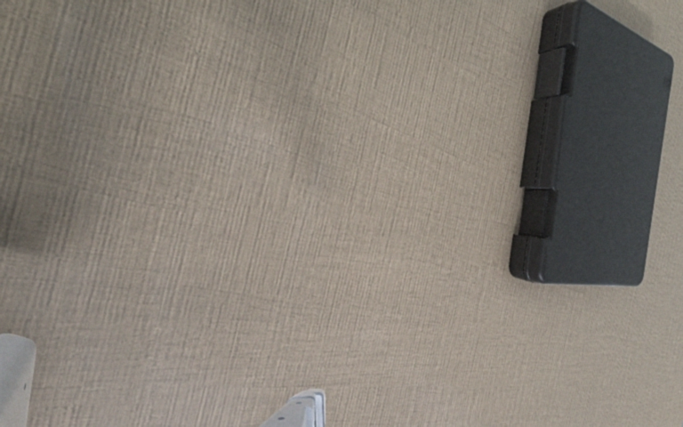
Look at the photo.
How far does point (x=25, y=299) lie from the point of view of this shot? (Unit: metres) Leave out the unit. 0.121
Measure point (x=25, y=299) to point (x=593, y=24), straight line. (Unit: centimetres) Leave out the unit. 27.7
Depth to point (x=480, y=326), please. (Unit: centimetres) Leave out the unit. 21.9
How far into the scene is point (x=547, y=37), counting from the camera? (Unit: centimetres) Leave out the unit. 21.9
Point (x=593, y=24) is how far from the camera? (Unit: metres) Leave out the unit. 0.214
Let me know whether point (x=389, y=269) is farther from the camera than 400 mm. No
